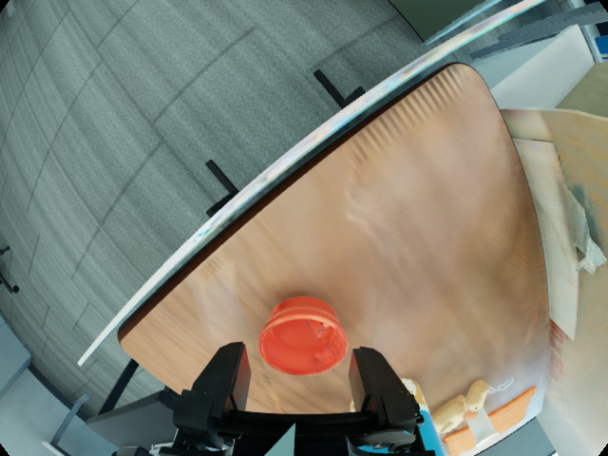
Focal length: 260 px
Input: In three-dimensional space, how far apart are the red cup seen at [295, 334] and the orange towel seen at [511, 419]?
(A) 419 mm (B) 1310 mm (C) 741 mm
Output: (A)
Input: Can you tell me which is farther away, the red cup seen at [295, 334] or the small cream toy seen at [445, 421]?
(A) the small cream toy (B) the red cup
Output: (A)
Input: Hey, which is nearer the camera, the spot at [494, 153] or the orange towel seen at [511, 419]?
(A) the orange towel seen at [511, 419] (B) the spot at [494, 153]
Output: (B)
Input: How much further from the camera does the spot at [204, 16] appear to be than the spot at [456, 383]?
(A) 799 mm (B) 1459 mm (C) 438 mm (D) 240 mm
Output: (C)
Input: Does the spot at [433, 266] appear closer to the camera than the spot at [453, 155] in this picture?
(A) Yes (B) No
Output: (B)
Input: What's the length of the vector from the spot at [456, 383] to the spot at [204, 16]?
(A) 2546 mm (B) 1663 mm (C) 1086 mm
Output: (C)
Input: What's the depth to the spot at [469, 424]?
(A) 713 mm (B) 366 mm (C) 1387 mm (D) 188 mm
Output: (D)
